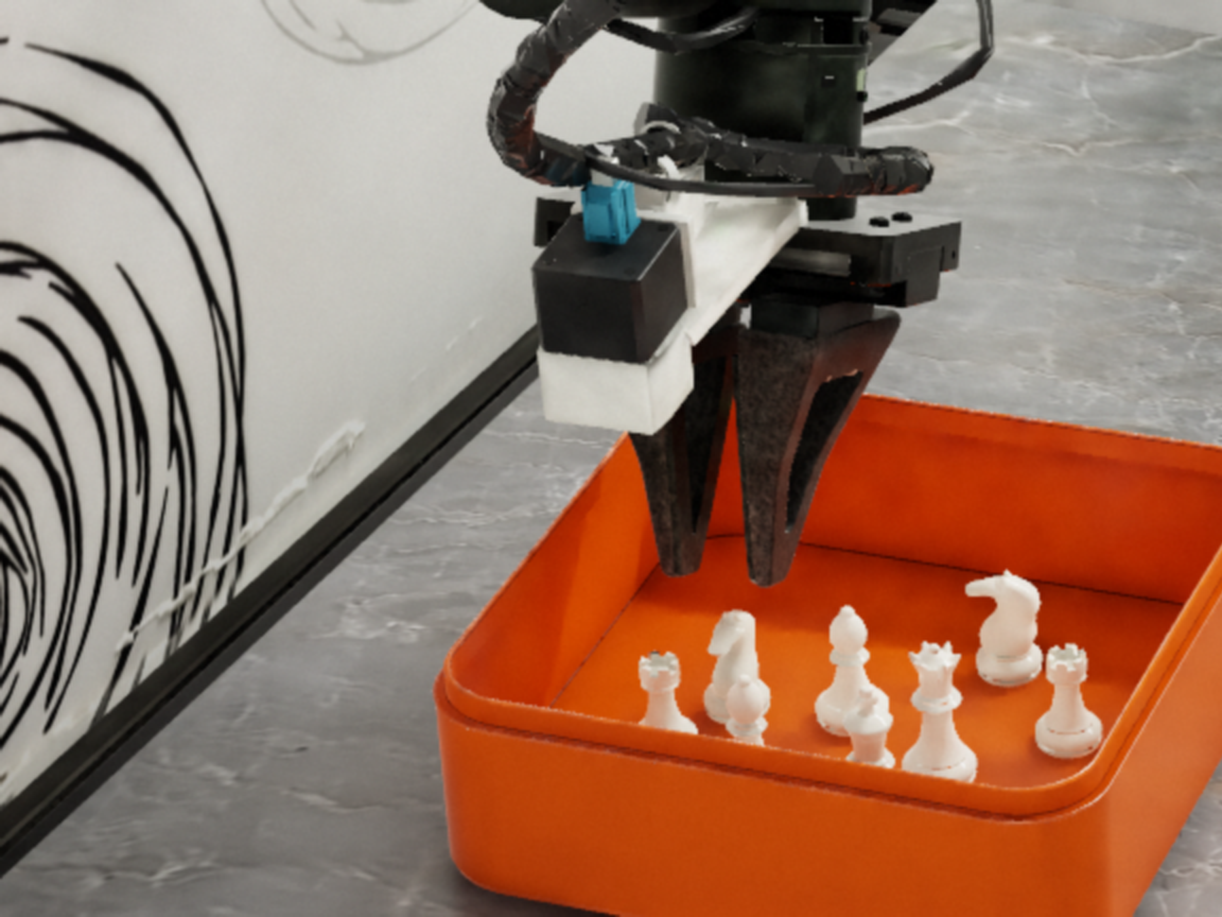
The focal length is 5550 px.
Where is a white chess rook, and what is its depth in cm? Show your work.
Location: (1053, 733)
Endpoints: (1068, 643), (1068, 757)
Size in pixels = 757 − 643 = 114 px
True size ≈ 3.1 cm
Depth = focal length × true size ÷ size in pixels = 5550 × 3.1 ÷ 114 = 150.9 cm
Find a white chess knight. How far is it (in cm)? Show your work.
Location: (998, 633)
Endpoints: (999, 575), (1015, 685)
Size in pixels = √((1015 − 999)² + (685 − 575)²) = 111 px
True size ≈ 3.2 cm
Depth = focal length × true size ÷ size in pixels = 5550 × 3.2 ÷ 111 = 160.0 cm
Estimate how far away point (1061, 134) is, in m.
1.828
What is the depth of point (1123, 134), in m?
1.826
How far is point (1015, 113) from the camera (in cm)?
184.3
